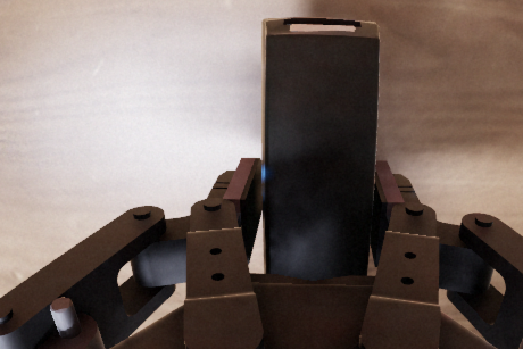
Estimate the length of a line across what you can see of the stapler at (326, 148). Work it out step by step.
Actual size ≈ 3.0 cm
Edge pixels: (261, 148), (376, 148)
Size in the image = 376 − 261 = 115 px
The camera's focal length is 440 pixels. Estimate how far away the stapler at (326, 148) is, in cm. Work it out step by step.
Distance = focal length × actual size ÷ size in the image = 440 × 3.0 ÷ 115 = 11.5 cm
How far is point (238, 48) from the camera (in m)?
0.18
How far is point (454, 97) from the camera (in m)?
0.18
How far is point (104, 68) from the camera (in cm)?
18.2
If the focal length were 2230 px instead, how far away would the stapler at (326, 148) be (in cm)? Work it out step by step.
Distance = focal length × actual size ÷ size in the image = 2230 × 3.0 ÷ 115 = 58.2 cm
